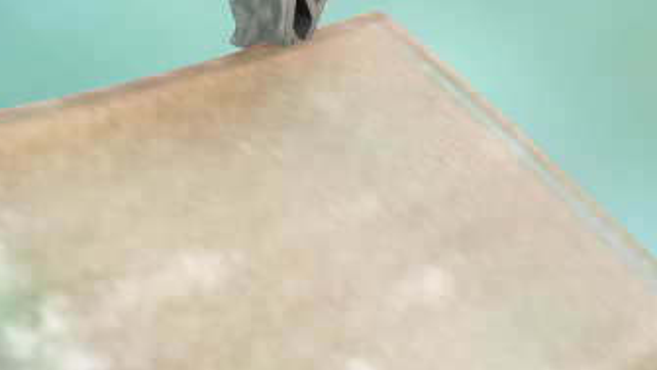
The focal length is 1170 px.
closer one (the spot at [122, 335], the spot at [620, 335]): the spot at [122, 335]
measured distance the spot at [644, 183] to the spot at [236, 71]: 13.0 inches
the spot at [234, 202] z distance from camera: 7.9 inches
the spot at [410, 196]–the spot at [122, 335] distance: 2.7 inches
